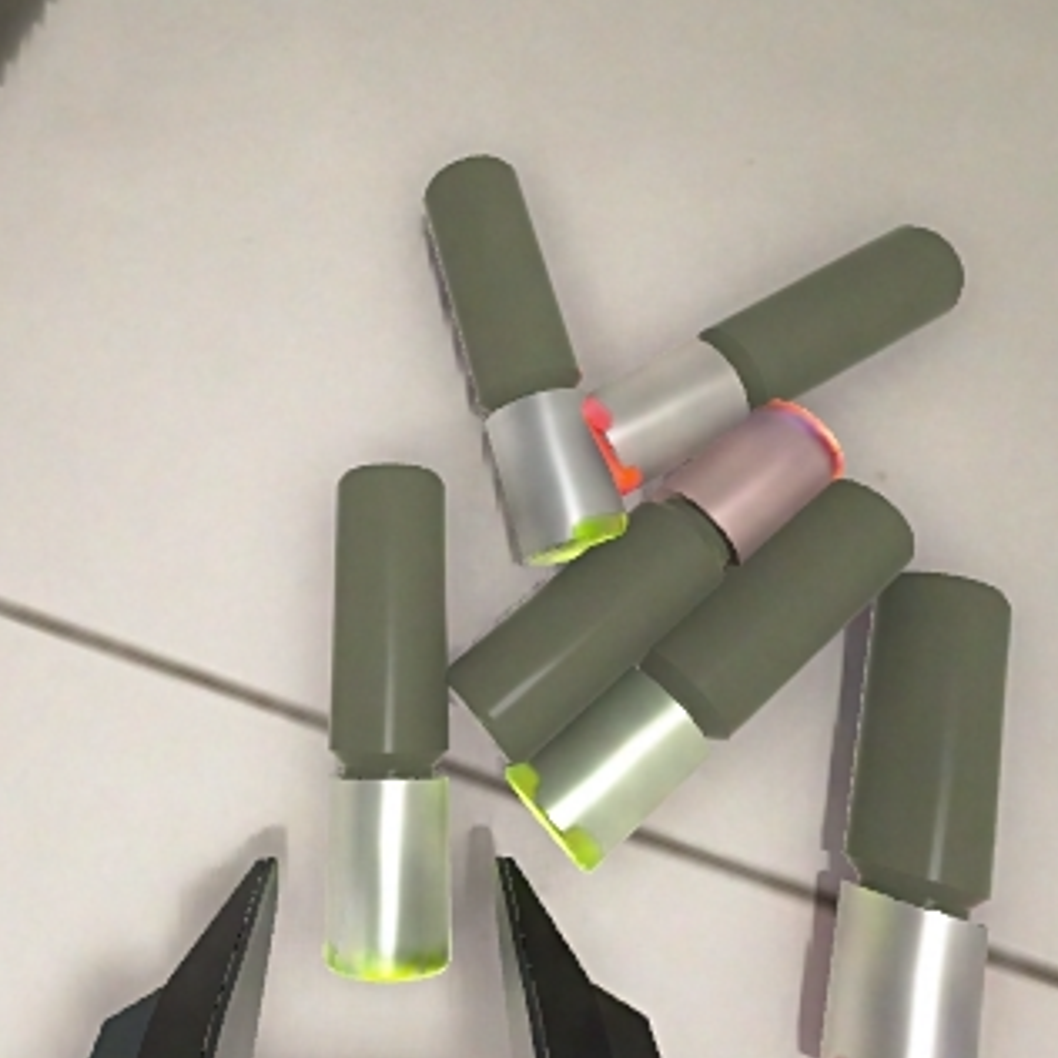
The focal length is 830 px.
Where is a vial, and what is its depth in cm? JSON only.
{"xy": [406, 832], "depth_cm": 12.5}
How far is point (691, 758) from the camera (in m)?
0.129
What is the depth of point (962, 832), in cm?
12.3
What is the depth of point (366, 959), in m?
0.120
